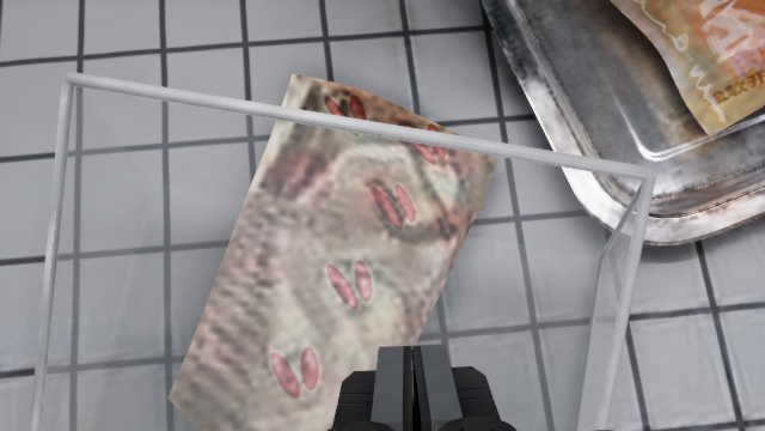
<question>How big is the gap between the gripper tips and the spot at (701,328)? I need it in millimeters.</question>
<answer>212 mm</answer>
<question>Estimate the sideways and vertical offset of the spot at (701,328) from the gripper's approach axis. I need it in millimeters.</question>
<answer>right by 125 mm; down by 42 mm</answer>
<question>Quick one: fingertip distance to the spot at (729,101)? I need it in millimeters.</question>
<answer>244 mm</answer>
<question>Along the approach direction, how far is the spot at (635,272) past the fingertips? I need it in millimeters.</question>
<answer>97 mm</answer>
